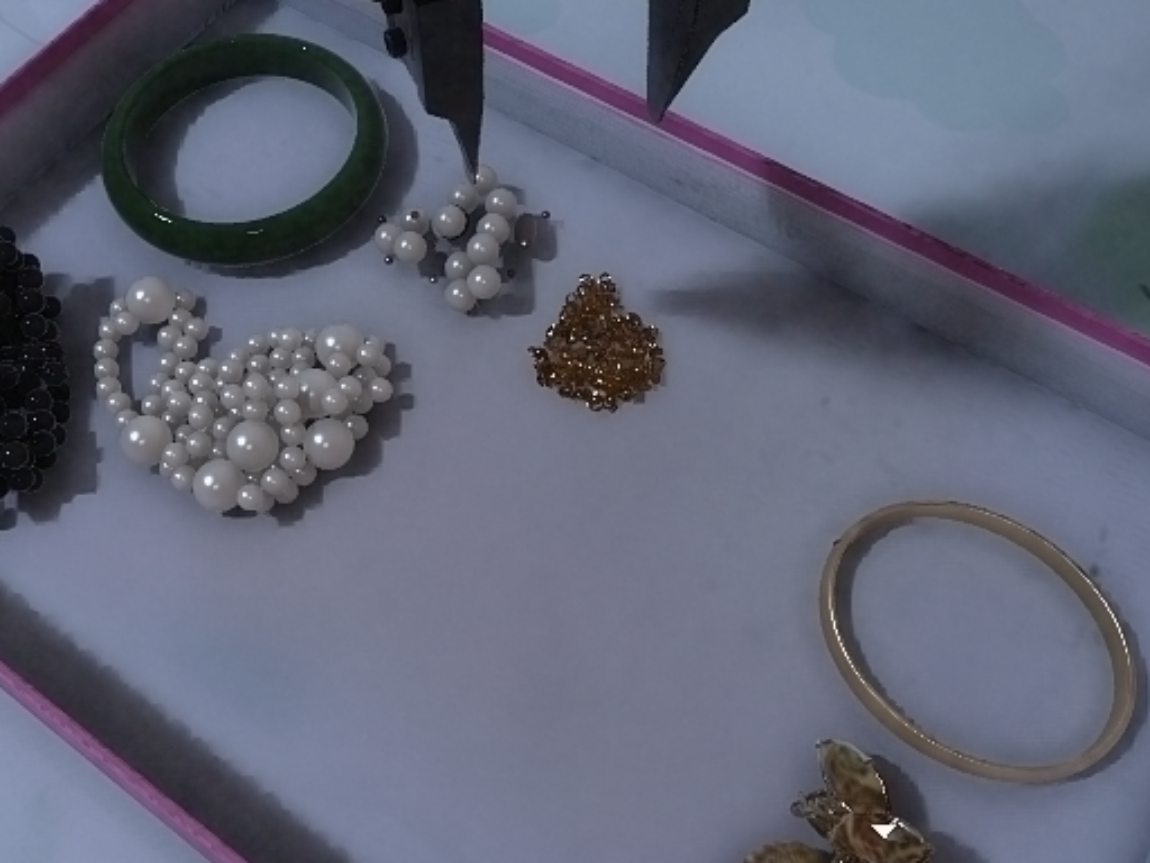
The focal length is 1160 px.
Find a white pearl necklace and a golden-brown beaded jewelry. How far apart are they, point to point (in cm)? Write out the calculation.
White pearl necklace: at (223, 459), depth ≈ 26.3 cm
Golden-brown beaded jewelry: at (567, 392), depth ≈ 27.7 cm
Gap across the image ≈ 8.0 cm
Depth gap = 27.7 - 26.3 = 1.4 cm
Total distance = √(gap across the image² + depth gap²) = √(8.0² + 1.4²) = 8.1 cm
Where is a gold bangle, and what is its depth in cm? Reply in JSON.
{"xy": [1085, 594], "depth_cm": 24.9}
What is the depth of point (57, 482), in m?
0.27
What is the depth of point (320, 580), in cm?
25.7
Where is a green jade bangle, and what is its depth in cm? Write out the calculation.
Pixel: (344, 198)
Edges: (101, 150), (385, 150)
Size in the image = 385 - 101 = 284 px
True size ≈ 7.4 cm
Distance from the camera = focal length × true size / size in the image = 1160 × 7.4 / 284 = 30.2 cm
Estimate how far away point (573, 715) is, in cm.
24.1
